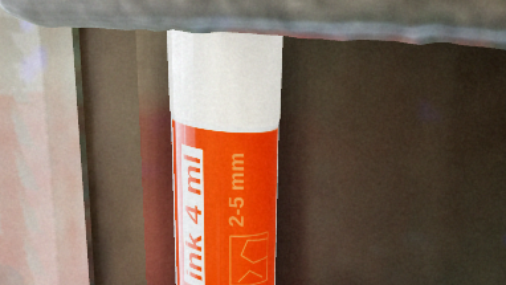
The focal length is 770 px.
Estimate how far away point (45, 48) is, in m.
0.112
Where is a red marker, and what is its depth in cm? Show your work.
Location: (236, 268)
Edges: (175, 253), (275, 253)
Span in pixels = 275 - 175 = 100 px
Real span ≈ 1.6 cm
Depth = focal length * real span / span in pixels = 770 * 1.6 / 100 = 12.3 cm
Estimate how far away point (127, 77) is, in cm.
11.8
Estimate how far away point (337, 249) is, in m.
0.125
